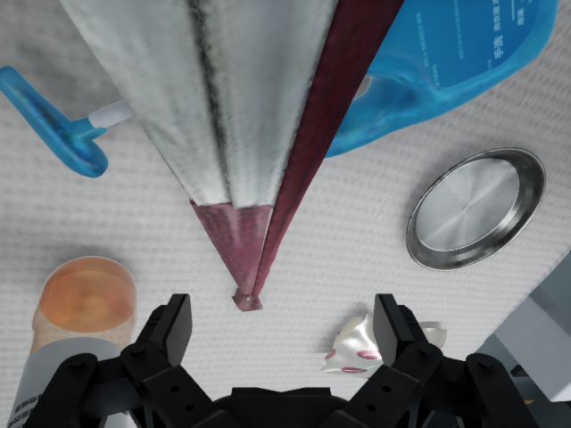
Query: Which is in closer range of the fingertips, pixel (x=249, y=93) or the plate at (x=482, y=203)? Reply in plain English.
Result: Pixel (x=249, y=93), it's closer.
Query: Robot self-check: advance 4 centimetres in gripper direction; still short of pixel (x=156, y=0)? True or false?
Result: false
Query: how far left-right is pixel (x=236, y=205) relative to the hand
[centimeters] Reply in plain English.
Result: 3.1 centimetres left to line up with pixel (x=236, y=205).
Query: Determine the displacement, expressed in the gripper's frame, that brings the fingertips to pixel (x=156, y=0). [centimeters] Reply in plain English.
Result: The gripper should go 5.3 centimetres left, 13.3 centimetres up and 2.1 centimetres forward.
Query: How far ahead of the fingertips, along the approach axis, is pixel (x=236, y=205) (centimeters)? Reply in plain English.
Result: Pixel (x=236, y=205): 8.4 centimetres.
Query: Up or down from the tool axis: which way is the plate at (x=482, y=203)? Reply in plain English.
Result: It's down.
